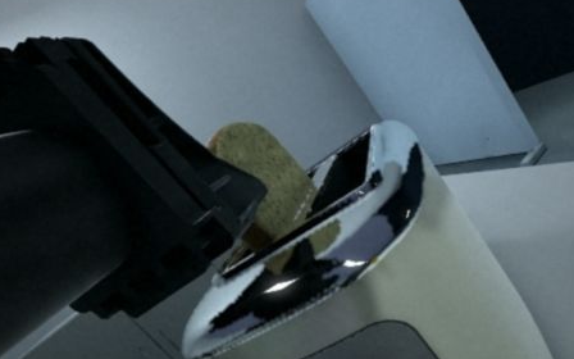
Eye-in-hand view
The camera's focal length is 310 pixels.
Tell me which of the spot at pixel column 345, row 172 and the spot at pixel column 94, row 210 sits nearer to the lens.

The spot at pixel column 94, row 210

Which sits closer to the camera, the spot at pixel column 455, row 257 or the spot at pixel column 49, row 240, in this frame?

The spot at pixel column 49, row 240

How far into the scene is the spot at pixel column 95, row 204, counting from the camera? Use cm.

~10.6 cm

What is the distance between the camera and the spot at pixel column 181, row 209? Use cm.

~11.4 cm

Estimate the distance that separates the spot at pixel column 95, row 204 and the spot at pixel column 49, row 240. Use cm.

~1.6 cm

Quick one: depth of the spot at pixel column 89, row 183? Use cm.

~10.6 cm

